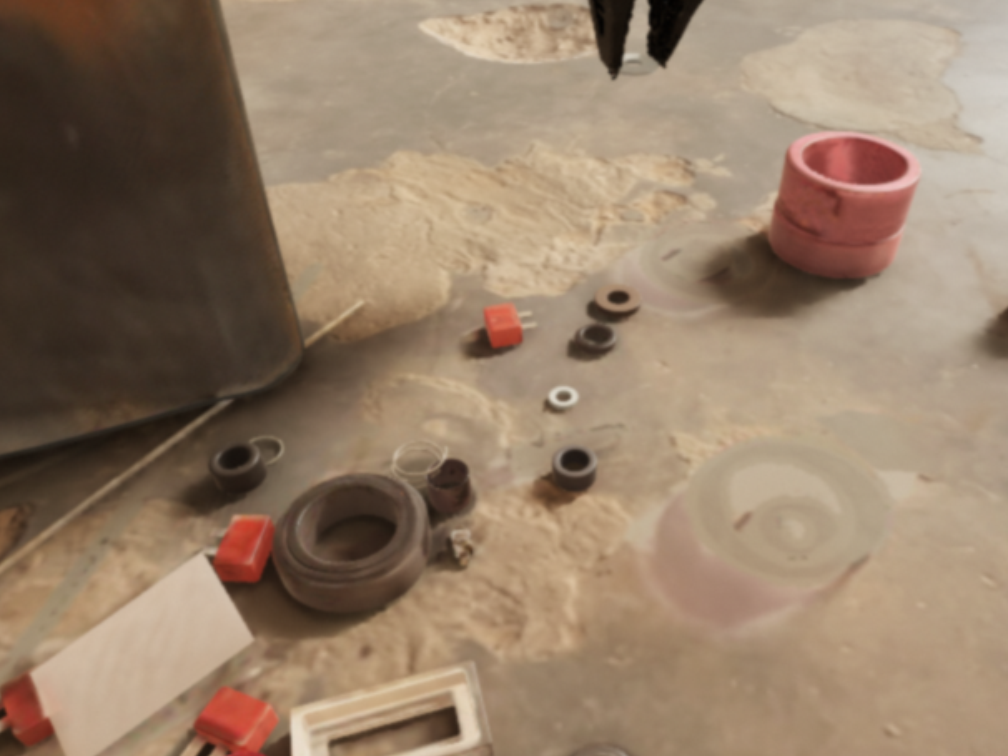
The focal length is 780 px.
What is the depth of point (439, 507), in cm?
30.5
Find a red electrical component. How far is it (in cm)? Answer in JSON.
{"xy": [242, 721], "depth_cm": 23.7}
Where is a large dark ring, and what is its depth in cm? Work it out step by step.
Pixel: (398, 563)
Endpoints: (271, 553), (430, 533)
Apparent size = sqrt((430 - 271)^2 + (553 - 533)^2) = 160 px
True size: about 5.6 cm
Distance from the camera = focal length * true size / apparent size = 780 * 5.6 / 160 = 27.3 cm
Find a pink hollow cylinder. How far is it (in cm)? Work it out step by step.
Pixel: (872, 257)
Endpoints: (768, 232), (896, 254)
Apparent size = sqrt((896 - 768)^2 + (254 - 232)^2) = 130 px
True size: about 6.9 cm
Distance from the camera = focal length * true size / apparent size = 780 * 6.9 / 130 = 41.4 cm
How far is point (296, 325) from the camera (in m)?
0.354
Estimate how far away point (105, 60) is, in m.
0.242
